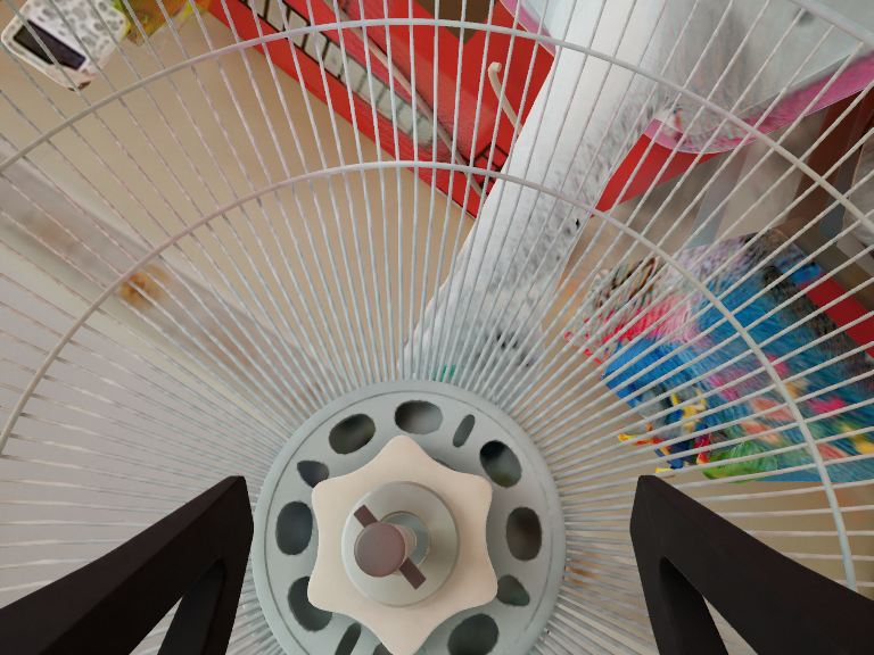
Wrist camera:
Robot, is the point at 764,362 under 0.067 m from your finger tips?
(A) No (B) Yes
A
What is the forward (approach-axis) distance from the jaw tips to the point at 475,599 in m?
0.021 m.
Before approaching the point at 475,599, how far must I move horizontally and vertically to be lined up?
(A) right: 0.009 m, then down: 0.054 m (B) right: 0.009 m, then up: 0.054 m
A
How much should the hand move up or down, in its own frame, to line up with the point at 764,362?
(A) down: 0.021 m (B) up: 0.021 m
A
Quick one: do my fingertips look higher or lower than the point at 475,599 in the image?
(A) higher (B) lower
A
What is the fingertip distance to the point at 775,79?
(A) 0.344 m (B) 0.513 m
A
